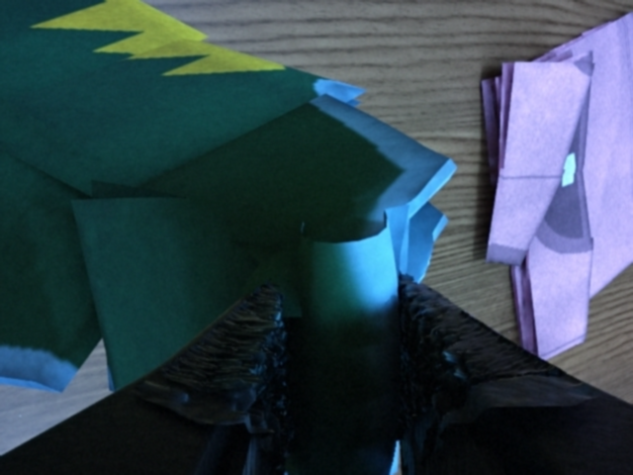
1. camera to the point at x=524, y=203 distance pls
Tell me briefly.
It's about 51.4 centimeters away.
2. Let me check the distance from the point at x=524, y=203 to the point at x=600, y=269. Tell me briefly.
Estimated: 18.5 centimeters.
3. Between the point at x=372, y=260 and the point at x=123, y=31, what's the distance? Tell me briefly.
Close to 19.4 centimeters.
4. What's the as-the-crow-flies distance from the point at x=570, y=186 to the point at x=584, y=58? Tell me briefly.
Roughly 9.9 centimeters in a straight line.
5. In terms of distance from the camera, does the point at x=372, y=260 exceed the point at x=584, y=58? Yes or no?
no
